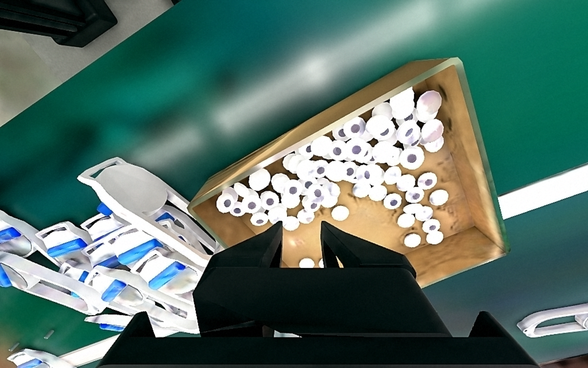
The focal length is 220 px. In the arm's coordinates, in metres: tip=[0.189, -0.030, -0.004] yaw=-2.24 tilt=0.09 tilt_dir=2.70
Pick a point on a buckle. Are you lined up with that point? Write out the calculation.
Buckle: at (127, 288)
Where the gripper would land: (298, 191)
Gap right in the picture ≈ -0.184 m
Gap up in the picture ≈ -0.110 m
Picture right, in the arm's axes = (cos(yaw), sin(yaw)) = (cos(-2.24), sin(-2.24)) = (-0.620, -0.784)
Picture up, in the arm's axes = (-sin(yaw), cos(yaw)) = (0.784, -0.620)
Move = gap right × picture right + gap up × picture up = -0.184 × (-0.620, -0.784) + (-0.110) × (0.784, -0.620) = (0.028, 0.212) m
Goal = tip + move = (0.189, -0.030) + (0.028, 0.212) = (0.217, 0.182) m
Length of the move = √(0.028² + 0.212²) = 0.214 m
Lined up (within 0.02 m)? 0.214 ≥ 0.02, so no
